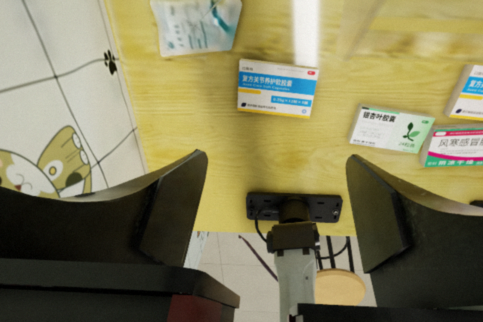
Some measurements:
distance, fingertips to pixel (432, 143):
39.7 cm
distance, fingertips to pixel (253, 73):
26.8 cm
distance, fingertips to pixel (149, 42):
34.9 cm
